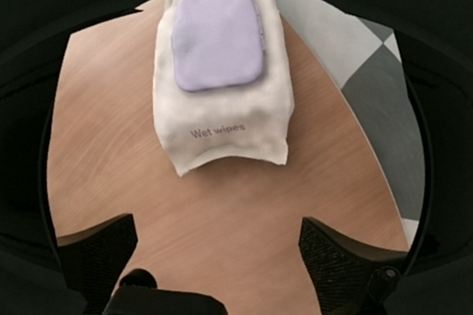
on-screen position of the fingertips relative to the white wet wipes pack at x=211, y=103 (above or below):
below
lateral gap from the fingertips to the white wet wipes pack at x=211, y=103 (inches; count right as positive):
-0.2
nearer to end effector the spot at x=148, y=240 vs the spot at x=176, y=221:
spot at x=176, y=221
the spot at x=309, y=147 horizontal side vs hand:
right
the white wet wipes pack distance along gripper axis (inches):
1.9
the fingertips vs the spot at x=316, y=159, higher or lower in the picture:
lower
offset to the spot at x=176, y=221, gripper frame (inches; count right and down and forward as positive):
[-2.1, 1.7, 3.6]
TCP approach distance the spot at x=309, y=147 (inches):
3.7
